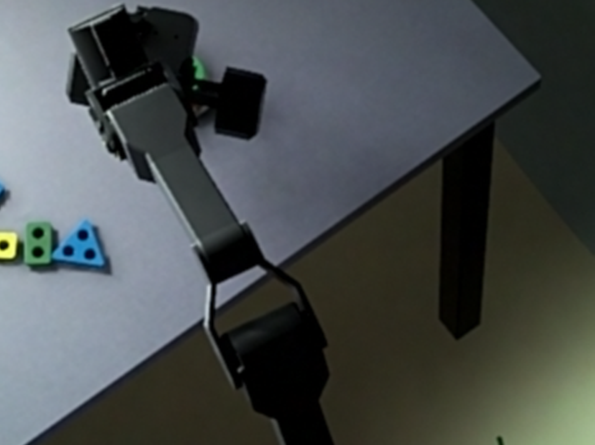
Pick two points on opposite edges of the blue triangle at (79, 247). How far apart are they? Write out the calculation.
True size ≈ 4.6 cm
Edge pixels: (52, 257), (96, 242)
Size in pixels = √((96 − 52)² + (257 − 242)²) = 46 px
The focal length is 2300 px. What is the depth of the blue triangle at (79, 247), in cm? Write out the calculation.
Distance = focal length × true size / size in pixels = 2300 × 4.6 / 46 = 230.0 cm
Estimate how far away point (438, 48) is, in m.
2.336
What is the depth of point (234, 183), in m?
2.298
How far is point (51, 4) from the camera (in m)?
2.419
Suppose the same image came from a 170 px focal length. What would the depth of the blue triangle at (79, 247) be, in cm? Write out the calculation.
Distance = focal length × true size / size in pixels = 170 × 4.6 / 46 = 17.0 cm
